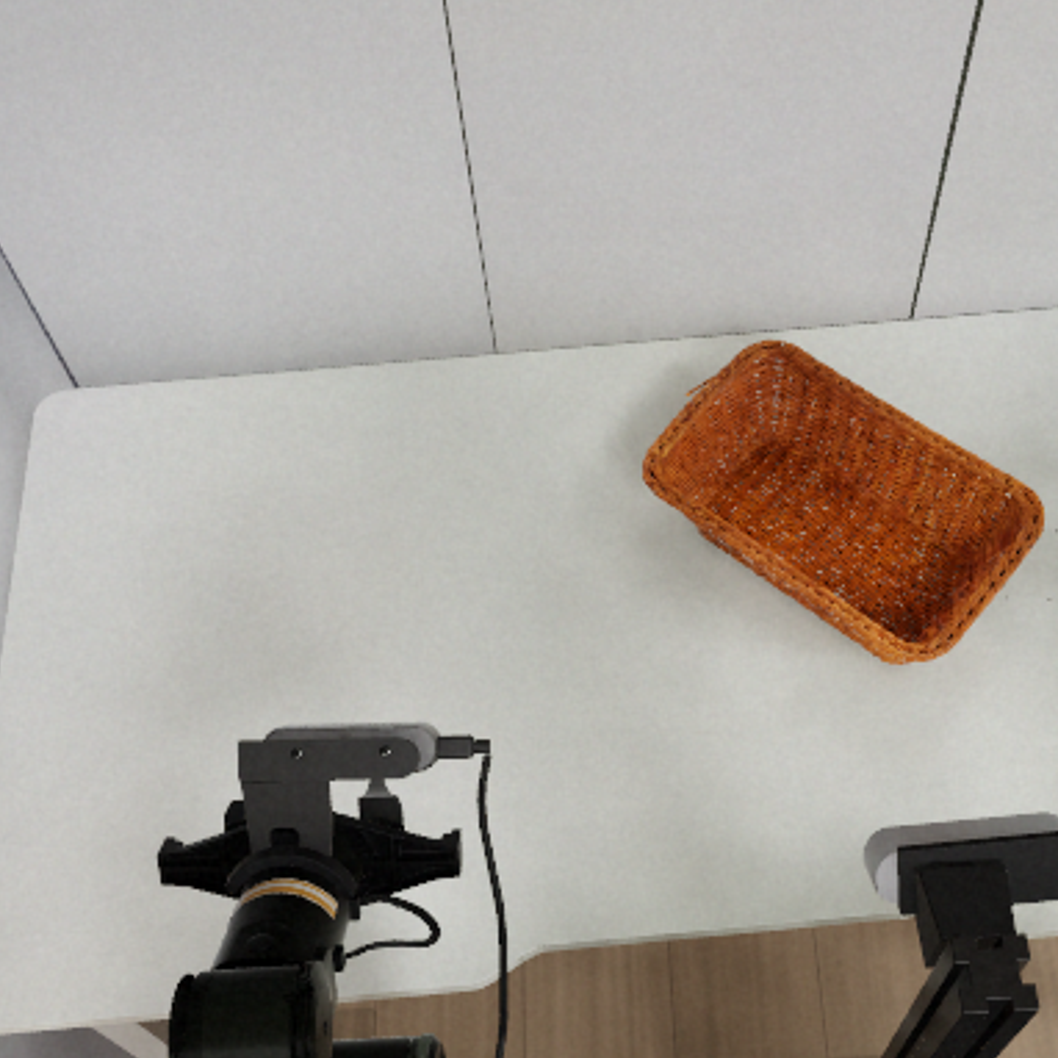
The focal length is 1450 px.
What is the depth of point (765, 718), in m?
1.193
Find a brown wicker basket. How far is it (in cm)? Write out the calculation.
Pixel: (699, 483)
Endpoints: (685, 393), (994, 599)
Apparent size = √((994 − 685)² + (599 − 393)²) = 371 px
Real size ≈ 31.1 cm
Distance from the camera = focal length × real size ÷ apparent size = 1450 × 31.1 ÷ 371 = 121.5 cm
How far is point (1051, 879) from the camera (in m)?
0.598
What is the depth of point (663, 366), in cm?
136.8
